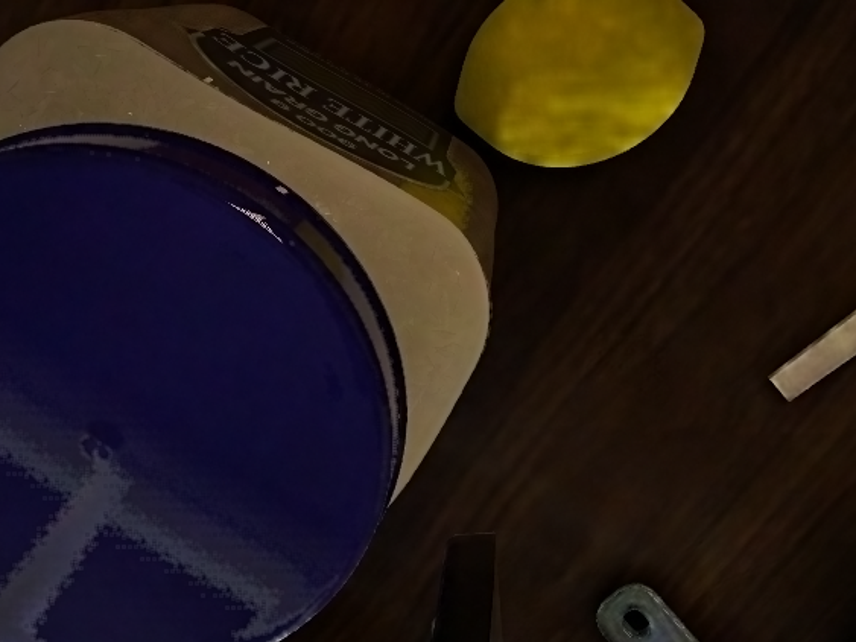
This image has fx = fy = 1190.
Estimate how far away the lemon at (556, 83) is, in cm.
29.0
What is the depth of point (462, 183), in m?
0.267
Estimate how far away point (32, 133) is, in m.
0.185
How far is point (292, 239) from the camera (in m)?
0.178
